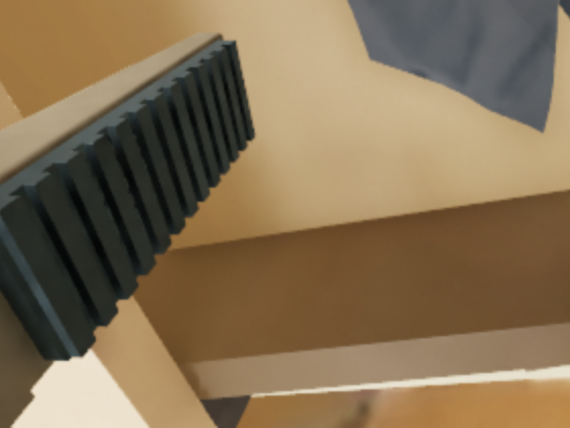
Depth reading at the point at (414, 45)?
1. 45.0 cm 2. 30.8 cm 3. 21.1 cm 4. 14.4 cm
4.
Along the viewing direction, how far away is the point at (438, 141)?
1. 16.6 cm 2. 35.3 cm
1.
does the camera sit more than 30 cm from the point at (428, 35)
1. Yes 2. No
2.
does the point at (237, 357) sit closer to the lens than the point at (90, 68) does
1. Yes 2. No
1.
What is the Euclidean distance between the point at (562, 135) and the point at (436, 74)?
1. 2.8 cm 2. 5.1 cm
2.
How far is the point at (562, 135) from me, looking through this camera?
1. 26.9 cm 2. 8.0 cm 3. 14.7 cm 4. 49.2 cm
3.
Compute the depth of the point at (436, 74) in camera coordinates.
1. 31.7 cm 2. 6.7 cm 3. 14.6 cm 4. 3.1 cm
3.
In three-dimensional space, how far apart are the point at (414, 45) and the point at (428, 35) in centimeters?
0.6 cm
